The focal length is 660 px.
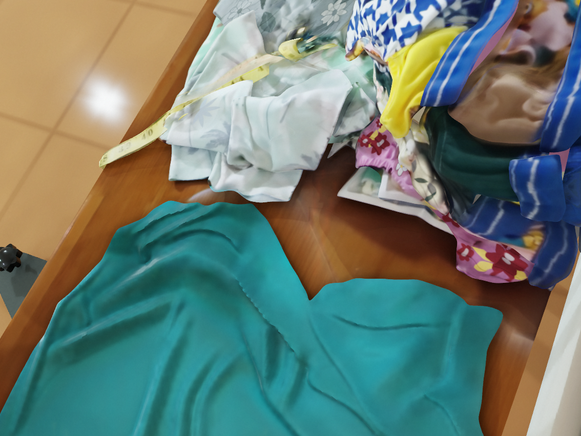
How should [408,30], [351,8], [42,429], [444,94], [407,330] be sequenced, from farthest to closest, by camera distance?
[351,8] → [42,429] → [407,330] → [408,30] → [444,94]

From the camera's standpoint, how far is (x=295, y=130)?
57.5 cm

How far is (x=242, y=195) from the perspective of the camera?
59.7cm

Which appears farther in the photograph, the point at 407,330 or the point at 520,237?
the point at 407,330

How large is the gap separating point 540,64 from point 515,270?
153 millimetres

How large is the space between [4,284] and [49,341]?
1018 mm

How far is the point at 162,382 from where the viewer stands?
0.546 m

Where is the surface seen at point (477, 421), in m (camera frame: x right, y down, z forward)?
(0.136, 0.148, 0.478)

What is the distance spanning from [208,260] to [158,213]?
74 mm

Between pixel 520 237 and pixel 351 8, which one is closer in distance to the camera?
pixel 520 237

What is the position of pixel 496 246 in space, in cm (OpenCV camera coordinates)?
(15.7, 2.2, 49.8)

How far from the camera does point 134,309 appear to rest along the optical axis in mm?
580

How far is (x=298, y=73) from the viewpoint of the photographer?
620mm

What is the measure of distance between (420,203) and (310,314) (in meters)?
0.127

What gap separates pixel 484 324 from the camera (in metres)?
0.508

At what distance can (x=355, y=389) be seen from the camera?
504mm

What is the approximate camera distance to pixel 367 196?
0.568 m
